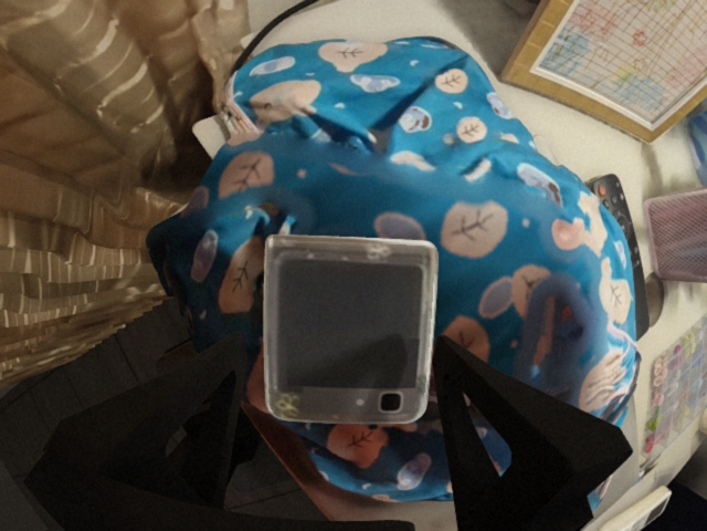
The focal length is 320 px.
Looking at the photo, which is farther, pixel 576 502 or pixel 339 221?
pixel 339 221

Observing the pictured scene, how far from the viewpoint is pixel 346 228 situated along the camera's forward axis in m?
0.153

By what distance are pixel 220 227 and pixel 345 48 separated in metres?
0.139

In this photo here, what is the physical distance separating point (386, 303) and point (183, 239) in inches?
4.87

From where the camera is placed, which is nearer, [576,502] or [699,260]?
[576,502]

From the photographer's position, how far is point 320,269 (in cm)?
13.3

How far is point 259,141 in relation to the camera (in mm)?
167

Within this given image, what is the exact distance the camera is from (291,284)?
0.435 feet

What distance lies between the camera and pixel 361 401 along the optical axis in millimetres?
135

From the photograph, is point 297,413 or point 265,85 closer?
point 297,413

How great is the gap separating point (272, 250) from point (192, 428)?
71.1 centimetres

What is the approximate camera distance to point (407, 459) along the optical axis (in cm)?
15.5

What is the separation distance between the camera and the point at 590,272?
0.155 meters

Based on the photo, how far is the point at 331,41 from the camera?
176 millimetres

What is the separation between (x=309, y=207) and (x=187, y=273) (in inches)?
3.22

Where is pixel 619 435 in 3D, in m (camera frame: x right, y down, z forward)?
(0.053, 0.034, 0.041)

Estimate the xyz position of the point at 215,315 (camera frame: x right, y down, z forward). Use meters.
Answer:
(-0.071, 0.026, 0.151)
